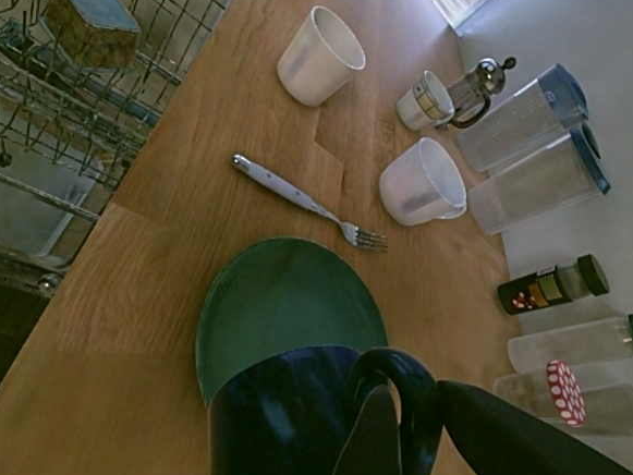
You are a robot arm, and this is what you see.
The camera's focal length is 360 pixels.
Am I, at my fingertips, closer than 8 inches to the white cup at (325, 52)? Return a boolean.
False
